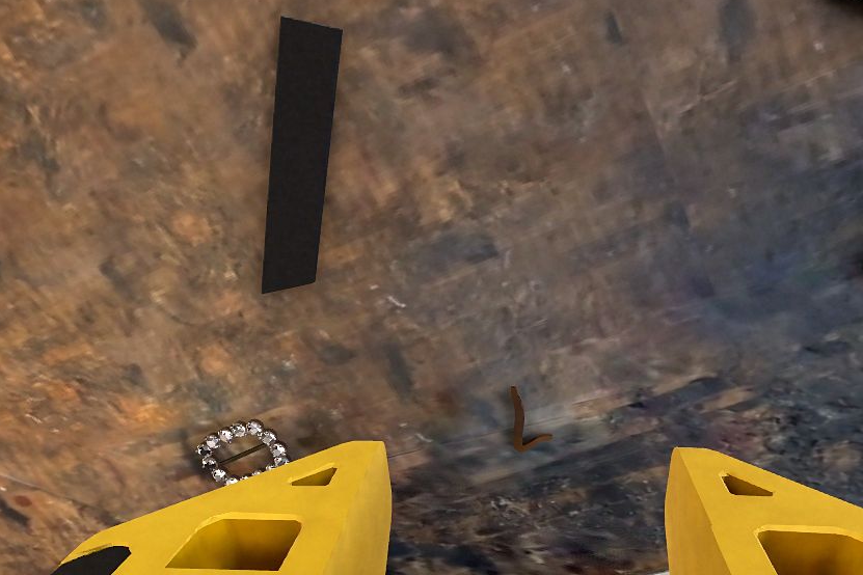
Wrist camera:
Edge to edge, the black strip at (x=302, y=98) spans 0.6 in.
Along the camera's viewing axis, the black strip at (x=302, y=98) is 7.5 in out.
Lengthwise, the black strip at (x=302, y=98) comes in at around 3.0 in.
